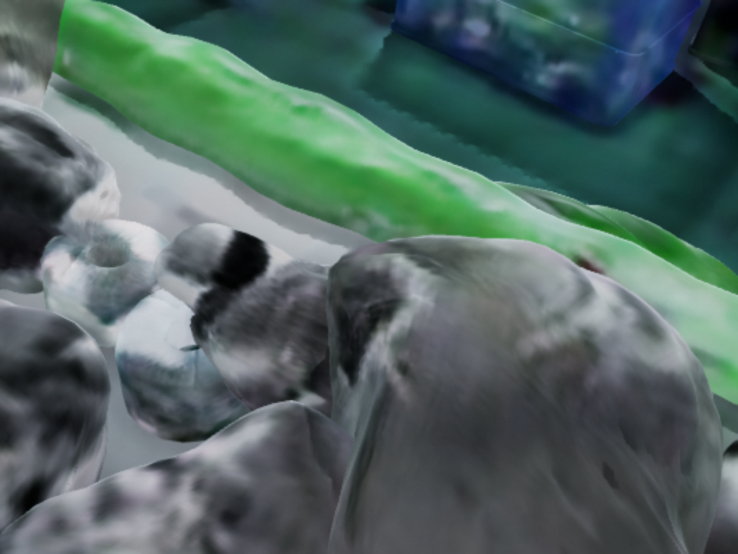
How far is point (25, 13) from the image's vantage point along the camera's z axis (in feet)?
1.099

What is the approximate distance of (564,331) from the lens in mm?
140

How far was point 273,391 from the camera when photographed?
20.9 centimetres

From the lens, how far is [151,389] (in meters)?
0.217

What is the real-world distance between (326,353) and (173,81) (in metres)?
0.157

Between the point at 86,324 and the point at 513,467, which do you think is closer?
the point at 513,467

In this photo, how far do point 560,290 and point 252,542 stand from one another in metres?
0.069

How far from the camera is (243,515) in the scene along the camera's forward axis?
0.512 ft

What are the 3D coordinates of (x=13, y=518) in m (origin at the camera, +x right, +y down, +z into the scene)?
(-0.065, 0.044, 0.158)

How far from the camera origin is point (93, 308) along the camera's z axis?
0.780 feet

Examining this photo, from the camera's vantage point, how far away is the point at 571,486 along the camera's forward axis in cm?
12.7

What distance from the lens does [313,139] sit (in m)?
0.310

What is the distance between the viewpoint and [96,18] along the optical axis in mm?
355

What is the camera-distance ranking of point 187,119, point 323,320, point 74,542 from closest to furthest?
point 74,542 → point 323,320 → point 187,119

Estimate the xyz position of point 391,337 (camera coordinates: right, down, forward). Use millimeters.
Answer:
(4, 10, 150)

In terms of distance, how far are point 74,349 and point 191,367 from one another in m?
0.036

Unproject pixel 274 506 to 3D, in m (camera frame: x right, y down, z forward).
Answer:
(-0.017, 0.041, 0.156)

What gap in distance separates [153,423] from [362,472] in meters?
0.111

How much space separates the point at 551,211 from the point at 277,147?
0.107 m

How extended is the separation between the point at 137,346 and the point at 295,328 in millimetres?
41

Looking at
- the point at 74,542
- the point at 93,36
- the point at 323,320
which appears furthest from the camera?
the point at 93,36

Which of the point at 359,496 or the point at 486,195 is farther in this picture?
the point at 486,195

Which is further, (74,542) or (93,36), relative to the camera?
(93,36)
